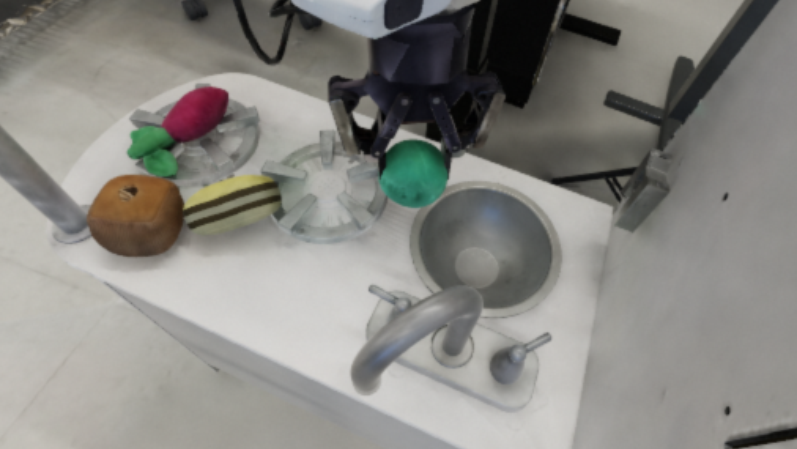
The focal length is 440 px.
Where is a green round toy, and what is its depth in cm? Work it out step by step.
Location: (421, 180)
Edges: (402, 206), (425, 142)
Size in pixels = sqrt((425 - 402)**2 + (206 - 142)**2) = 68 px
Physical size ~ 6.3 cm
Depth = focal length * physical size / size in pixels = 440 * 6.3 / 68 = 40.8 cm
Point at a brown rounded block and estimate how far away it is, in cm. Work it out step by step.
Location: (148, 219)
Edges: (135, 174), (135, 256)
Size in pixels = 256 - 174 = 82 px
Physical size ~ 7.7 cm
Depth = focal length * physical size / size in pixels = 440 * 7.7 / 82 = 41.3 cm
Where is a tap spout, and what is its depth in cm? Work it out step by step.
Location: (400, 330)
Edges: (351, 367), (483, 307)
Size in pixels = sqrt((483 - 351)**2 + (367 - 307)**2) = 145 px
Physical size ~ 9.2 cm
Depth = focal length * physical size / size in pixels = 440 * 9.2 / 145 = 27.9 cm
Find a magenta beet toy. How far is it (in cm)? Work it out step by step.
Location: (188, 114)
Edges: (144, 162), (210, 86)
Size in pixels = sqrt((210 - 144)**2 + (162 - 86)**2) = 101 px
Physical size ~ 10.3 cm
Depth = focal length * physical size / size in pixels = 440 * 10.3 / 101 = 44.9 cm
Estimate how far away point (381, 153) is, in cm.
38.1
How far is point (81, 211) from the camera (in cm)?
43.0
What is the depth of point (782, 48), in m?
0.27
